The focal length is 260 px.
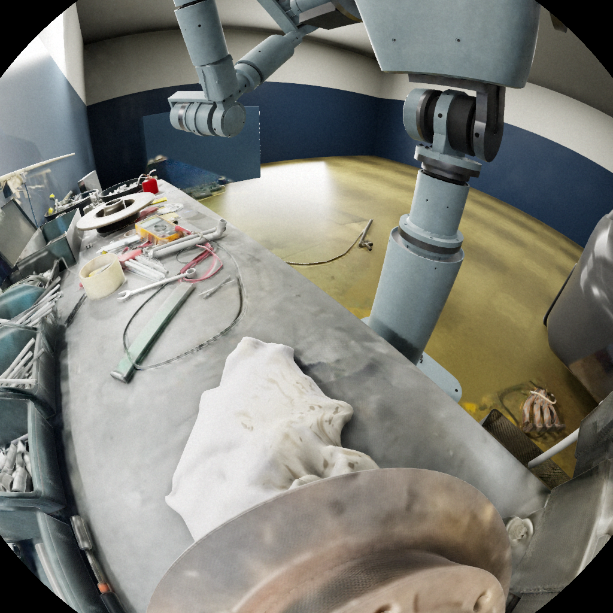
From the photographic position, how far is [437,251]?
42.6 cm

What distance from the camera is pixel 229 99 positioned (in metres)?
0.312

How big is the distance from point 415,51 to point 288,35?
1.123ft

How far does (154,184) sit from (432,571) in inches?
47.67

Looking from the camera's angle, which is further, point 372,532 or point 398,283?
point 398,283

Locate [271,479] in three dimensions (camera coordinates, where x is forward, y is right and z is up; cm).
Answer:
(18.3, -2.9, -14.2)

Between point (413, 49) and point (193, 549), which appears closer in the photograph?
point (193, 549)

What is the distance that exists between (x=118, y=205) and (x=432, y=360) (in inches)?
45.54

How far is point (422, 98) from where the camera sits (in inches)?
12.22

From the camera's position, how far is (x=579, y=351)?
0.818 meters

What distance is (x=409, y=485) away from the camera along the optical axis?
4.82 inches

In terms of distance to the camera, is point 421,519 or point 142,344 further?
point 142,344

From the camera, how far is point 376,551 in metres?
0.098

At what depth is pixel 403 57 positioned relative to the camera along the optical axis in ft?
0.781

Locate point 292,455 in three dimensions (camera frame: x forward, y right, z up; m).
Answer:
(0.199, -0.012, -0.127)

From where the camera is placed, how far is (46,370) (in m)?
0.234

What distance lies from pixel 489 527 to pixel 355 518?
11.6 cm
